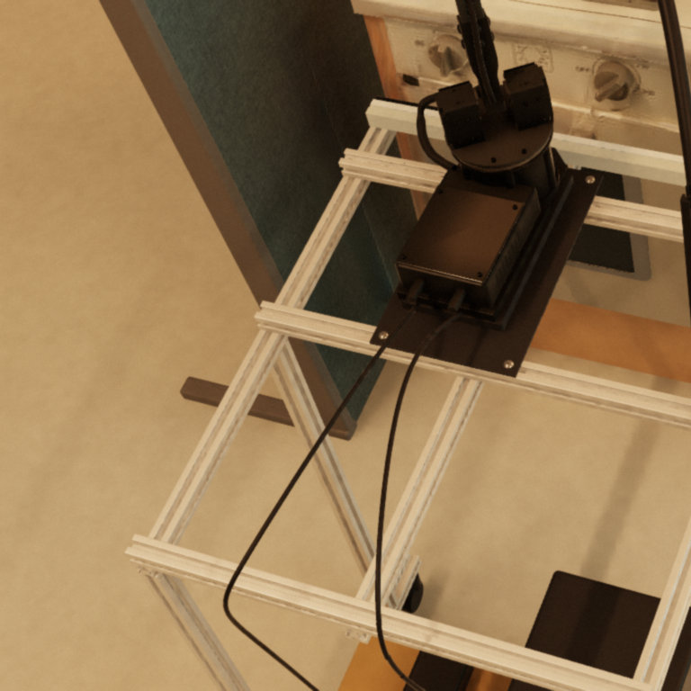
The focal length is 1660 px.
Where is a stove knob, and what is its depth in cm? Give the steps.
Pixel: (450, 48)
Endpoints: (435, 36), (458, 71)
Size in pixels = √((458 − 435)² + (71 − 36)²) = 42 px
Physical size ≈ 4.4 cm
Distance = focal length × physical size ÷ size in pixels = 1660 × 4.4 ÷ 42 = 173.9 cm
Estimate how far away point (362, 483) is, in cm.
219.2
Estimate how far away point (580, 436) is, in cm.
217.9
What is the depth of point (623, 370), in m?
2.229
